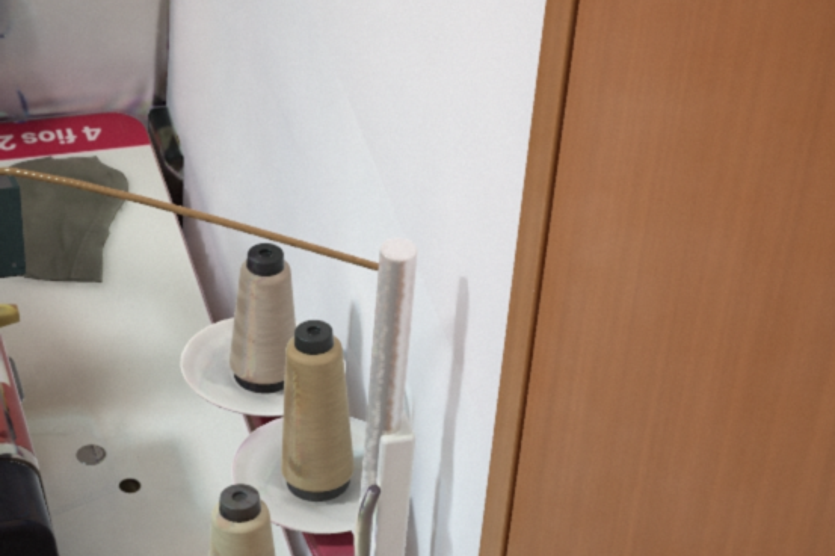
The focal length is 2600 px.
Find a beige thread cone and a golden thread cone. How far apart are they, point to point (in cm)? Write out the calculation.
Beige thread cone: at (271, 284), depth: about 194.8 cm
Golden thread cone: at (323, 416), depth: about 186.3 cm
Difference in the image plane: about 10.6 cm
Depth difference = 194.8 - 186.3 = 8.5 cm
Distance = sqrt(difference in the image plane^2 + depth difference^2) = sqrt(10.6^2 + 8.5^2) = 13.6 cm
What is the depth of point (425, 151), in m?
1.767
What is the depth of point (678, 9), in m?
1.241
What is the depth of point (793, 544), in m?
1.173
